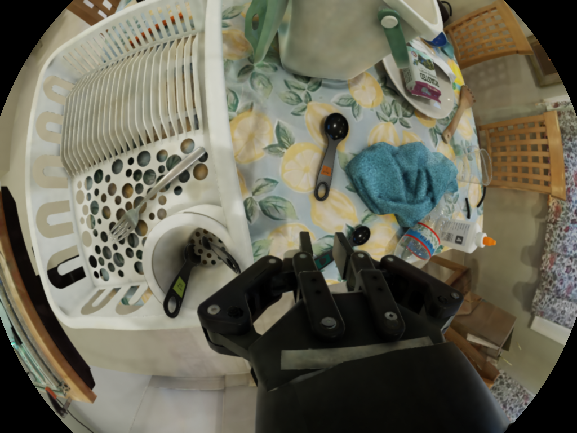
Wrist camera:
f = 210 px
Which way and how far, horizontally and vertically, to line the fingers up with the white dish rack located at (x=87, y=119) in inches? Format: JSON Use signs: + is right and down.
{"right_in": -14.2, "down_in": -6.3}
Alignment to the medium black measuring spoon located at (x=178, y=288), two components please: lateral and vertical. Answer in inches. Format: JSON Use signs: + is right and down.
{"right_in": -6.0, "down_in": 2.8}
Figure out if the end effector must move up or down in its own image frame to point at the blue cloth located at (x=413, y=185). Format: JSON
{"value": "up"}
